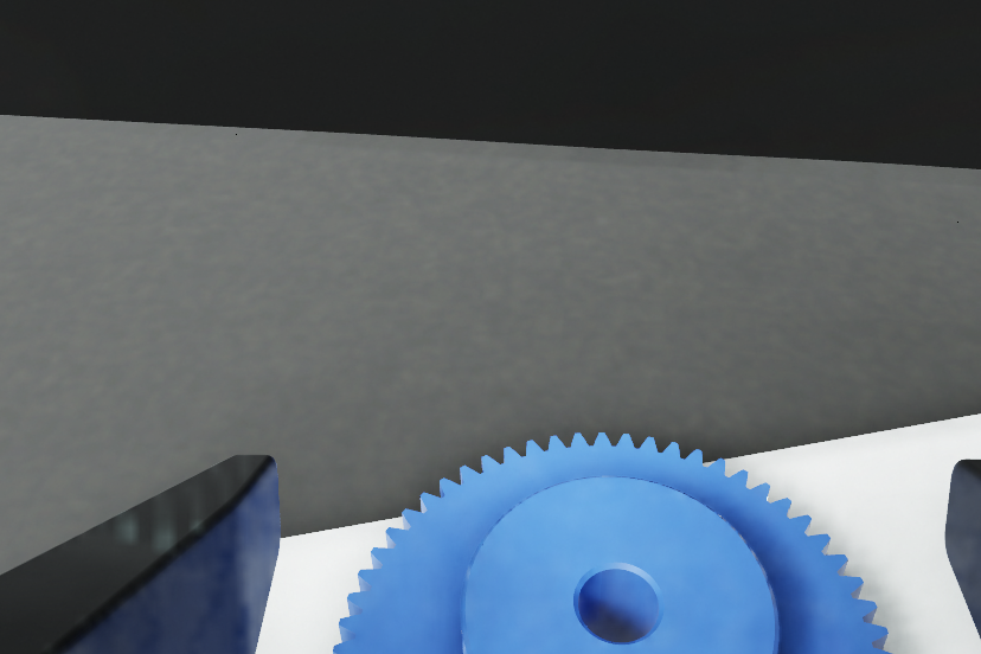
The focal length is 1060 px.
Query: Should you shift left or right to be lined up with the spot at [306, 538]?
Result: Hmm, left.
Query: Should you shift left or right to be lined up with the spot at [497, 164]?
Result: Hmm, left.
Query: Looking through the gripper camera, what's the vertical distance between the gripper's aim line and the spot at [306, 538]?
Result: I'd say 2.1 centimeters down.
Query: Forward gap along the gripper's axis between gripper tips and the spot at [497, 164]?
Result: Close to 11.8 centimeters.
